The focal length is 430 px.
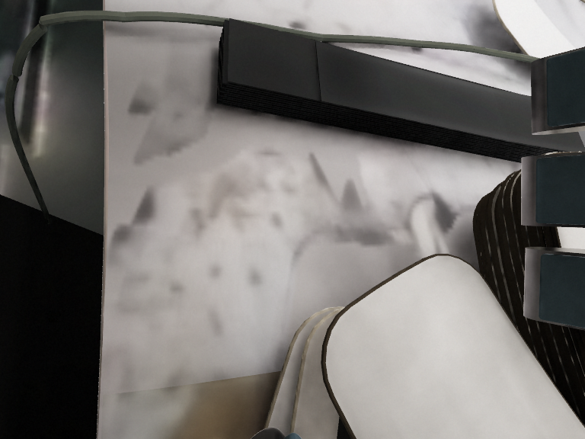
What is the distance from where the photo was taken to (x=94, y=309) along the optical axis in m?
0.458

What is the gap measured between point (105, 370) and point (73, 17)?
0.515 feet

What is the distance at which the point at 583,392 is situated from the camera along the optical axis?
162 millimetres

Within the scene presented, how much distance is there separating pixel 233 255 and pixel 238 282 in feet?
0.038

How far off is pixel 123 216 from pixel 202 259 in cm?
3.5

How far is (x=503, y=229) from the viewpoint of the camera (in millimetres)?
192

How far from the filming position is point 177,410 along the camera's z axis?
145 mm

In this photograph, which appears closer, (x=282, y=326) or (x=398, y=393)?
(x=398, y=393)

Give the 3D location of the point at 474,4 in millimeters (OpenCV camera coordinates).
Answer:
(143, -169, 339)

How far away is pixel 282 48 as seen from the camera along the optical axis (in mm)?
213

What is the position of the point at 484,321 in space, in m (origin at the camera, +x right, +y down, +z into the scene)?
(0.065, 0.035, 0.146)

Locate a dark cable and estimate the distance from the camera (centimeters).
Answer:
(183,16), 21.0 centimeters

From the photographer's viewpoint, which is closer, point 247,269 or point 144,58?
point 247,269

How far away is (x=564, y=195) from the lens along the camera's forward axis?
139mm

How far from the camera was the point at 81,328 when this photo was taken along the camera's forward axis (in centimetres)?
44.6

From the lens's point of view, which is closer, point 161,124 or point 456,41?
point 161,124

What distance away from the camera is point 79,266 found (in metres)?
0.472

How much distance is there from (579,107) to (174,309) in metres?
0.151

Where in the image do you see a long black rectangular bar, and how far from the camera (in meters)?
[372, 87], 0.222 meters
